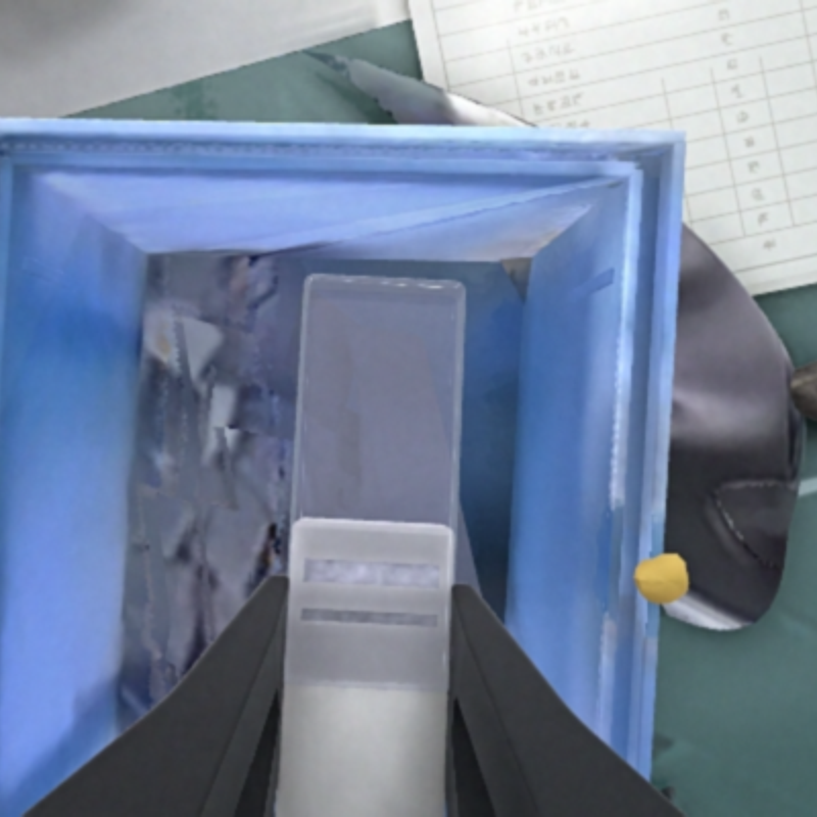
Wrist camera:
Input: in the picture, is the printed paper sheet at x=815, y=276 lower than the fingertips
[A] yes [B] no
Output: B
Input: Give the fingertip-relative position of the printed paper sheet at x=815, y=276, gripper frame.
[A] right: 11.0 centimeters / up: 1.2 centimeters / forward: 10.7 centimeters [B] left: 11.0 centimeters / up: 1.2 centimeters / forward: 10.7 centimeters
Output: A
